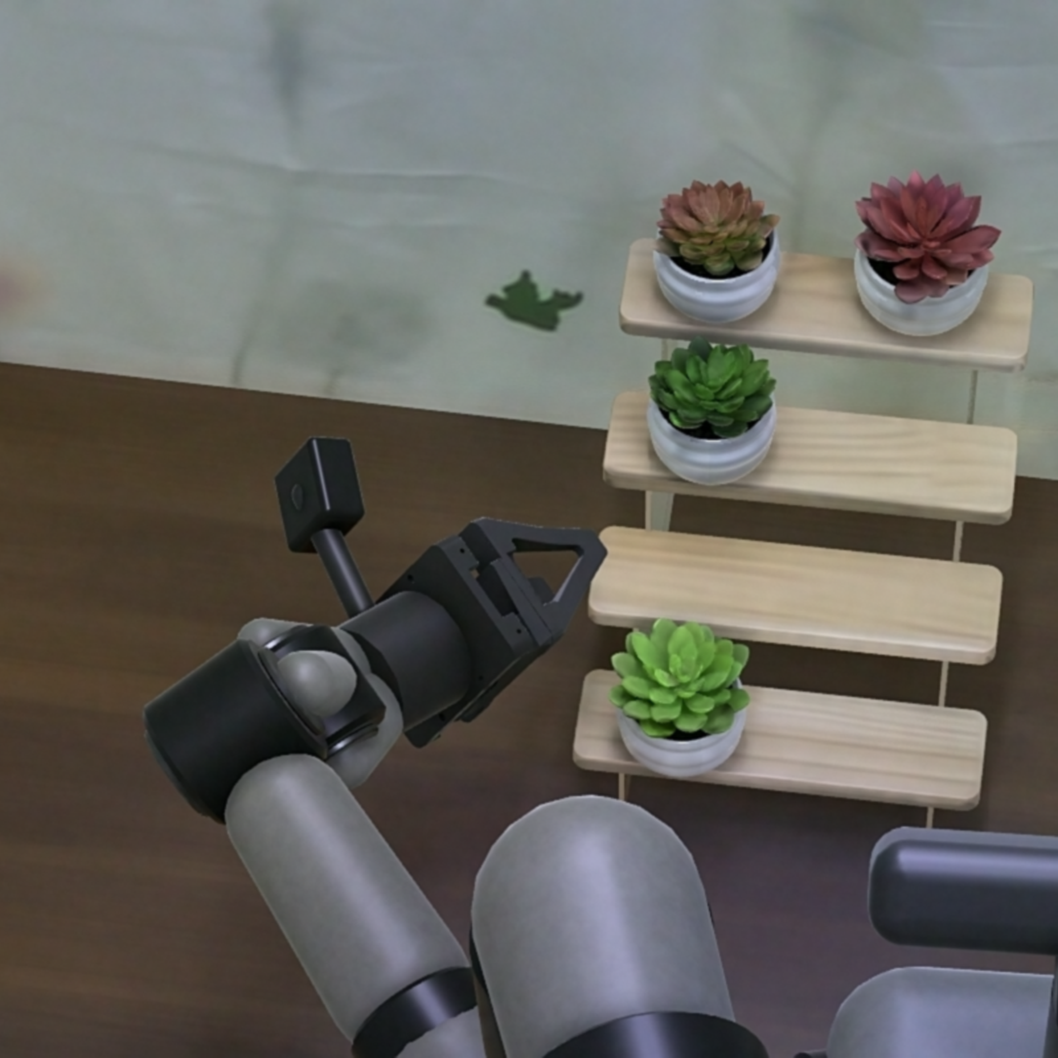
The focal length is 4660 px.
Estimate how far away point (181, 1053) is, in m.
2.219
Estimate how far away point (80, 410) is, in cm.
245.6
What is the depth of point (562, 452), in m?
2.444
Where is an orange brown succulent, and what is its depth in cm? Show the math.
Pixel: (706, 283)
Edge pixels: (715, 185), (715, 322)
Size in the image = 322 - 185 = 137 px
Real size ≈ 6.9 cm
Depth = focal length * real size / size in the image = 4660 * 6.9 / 137 = 234.7 cm
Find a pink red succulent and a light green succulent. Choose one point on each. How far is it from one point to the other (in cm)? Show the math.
Pink red succulent: at (914, 258), depth ≈ 222.6 cm
Light green succulent: at (664, 730), depth ≈ 221.3 cm
Gap across the image ≈ 25.5 cm
Depth gap = 222.6 - 221.3 = 1.3 cm
Straight-line distance = sqrt(gap across the image^2 + depth gap^2) = sqrt(25.5^2 + 1.3^2) = 25.5 cm
